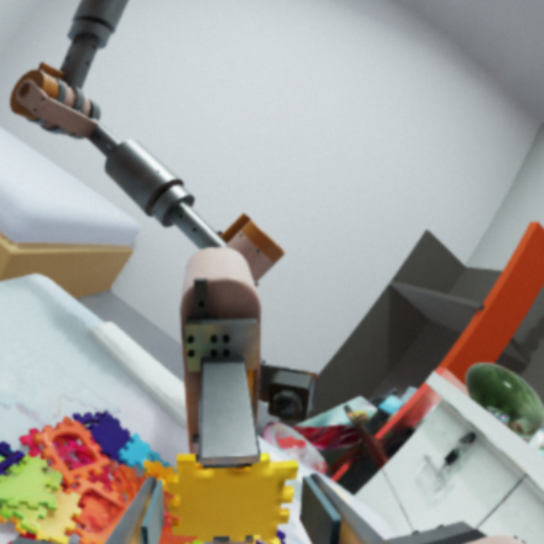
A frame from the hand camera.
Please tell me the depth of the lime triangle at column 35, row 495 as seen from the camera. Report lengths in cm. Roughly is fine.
16
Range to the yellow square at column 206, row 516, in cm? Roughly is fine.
13
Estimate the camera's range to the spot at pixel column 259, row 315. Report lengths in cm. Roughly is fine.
20
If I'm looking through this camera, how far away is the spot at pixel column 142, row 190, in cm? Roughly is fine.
41
